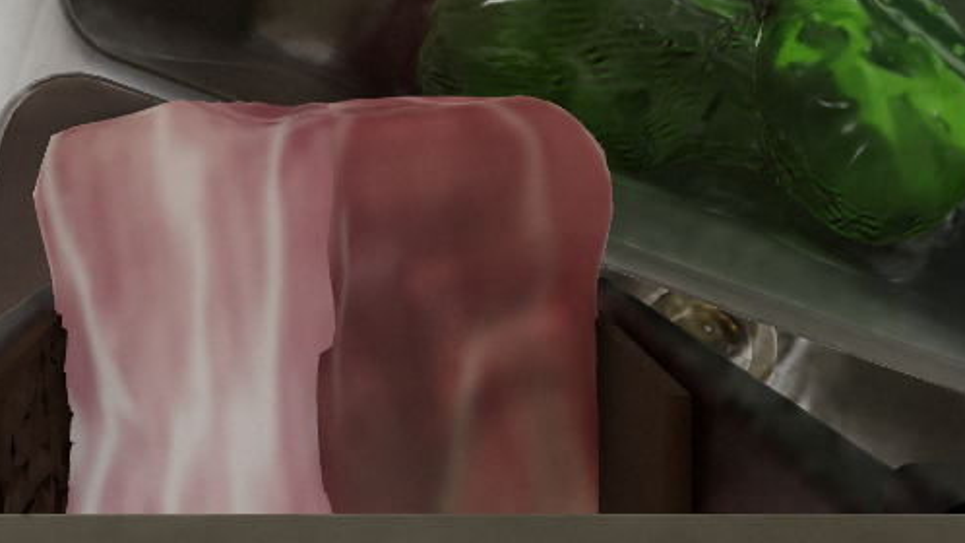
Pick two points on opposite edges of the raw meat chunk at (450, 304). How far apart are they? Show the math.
Real size ≈ 3.3 cm
Opposite edges: (333, 300), (596, 311)
Size in the image = √((596 - 333)² + (311 - 300)²) = 263 px
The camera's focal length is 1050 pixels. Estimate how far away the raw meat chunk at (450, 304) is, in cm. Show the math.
Depth = focal length × real size / size in the image = 1050 × 3.3 / 263 = 13.2 cm
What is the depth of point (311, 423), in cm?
13.1
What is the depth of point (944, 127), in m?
0.43
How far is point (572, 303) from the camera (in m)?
0.13
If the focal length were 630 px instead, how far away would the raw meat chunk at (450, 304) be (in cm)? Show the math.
Depth = focal length × real size / size in the image = 630 × 3.3 / 263 = 7.9 cm
